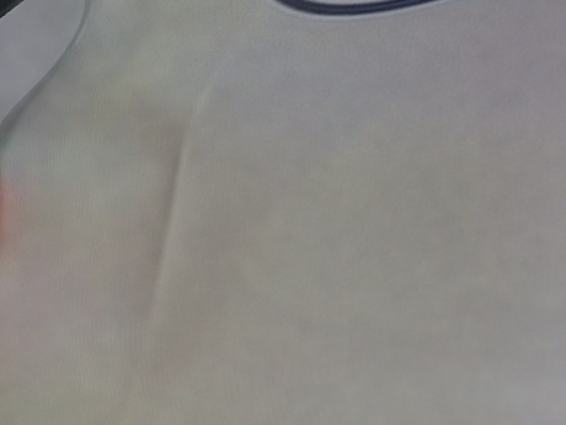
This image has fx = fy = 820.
Find the depth of the spot at column 515, row 339.
a) 334 millimetres
b) 202 millimetres
b
the spot at column 472, row 72 or the spot at column 217, row 118 nearer to camera
a) the spot at column 472, row 72
b) the spot at column 217, row 118
a
Find the distance between the spot at column 237, row 310 and the camera.
a) 570 millimetres
b) 266 millimetres
c) 124 millimetres
b
please estimate depth for the spot at column 483, row 232
a) 222 millimetres
b) 486 millimetres
c) 1065 millimetres
d) 2331 millimetres
a
